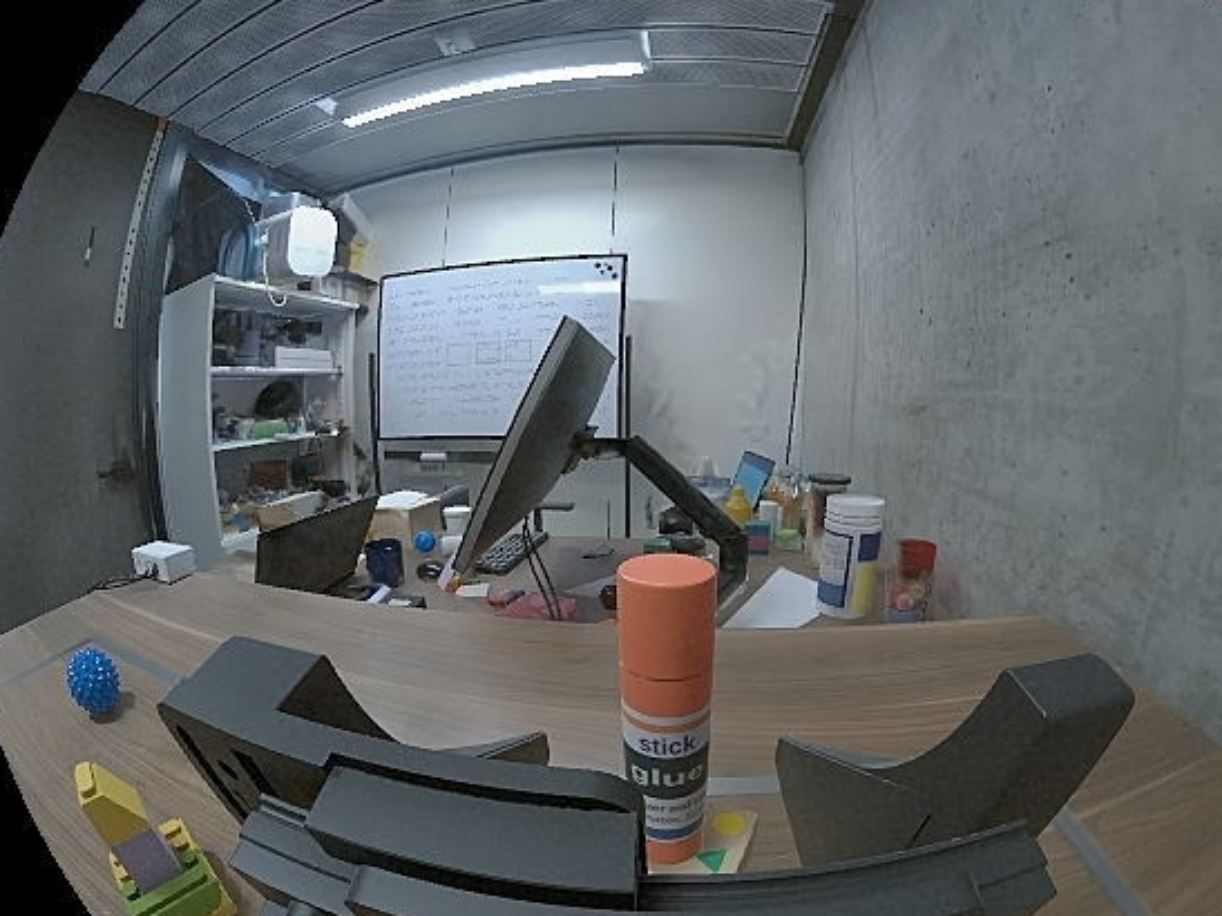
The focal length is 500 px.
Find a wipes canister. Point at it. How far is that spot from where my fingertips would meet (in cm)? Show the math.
Where the fingertips would meet: pixel (662, 748), depth ≈ 14.7 cm
Wipes canister: pixel (841, 537), depth ≈ 82.4 cm
Ahead = object depth − fingertip depth = 82.4 − 14.7 = 67.7 cm
Right of the fingertips ≈ 27.5 cm
Down from the fingertips ≈ -0.4 cm
Straight-line distance = √(ahead² + right² + down²) = √(67.7² + 27.5² + (-0.4)²) = 73.1 cm
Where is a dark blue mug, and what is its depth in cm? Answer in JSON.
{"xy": [383, 570], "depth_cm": 87.6}
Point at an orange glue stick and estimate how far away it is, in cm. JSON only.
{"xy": [669, 738], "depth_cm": 12.4}
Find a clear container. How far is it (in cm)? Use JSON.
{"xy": [914, 595], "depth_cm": 76.8}
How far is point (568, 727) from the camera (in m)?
0.367
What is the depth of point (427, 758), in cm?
3.6
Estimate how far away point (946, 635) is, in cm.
51.6
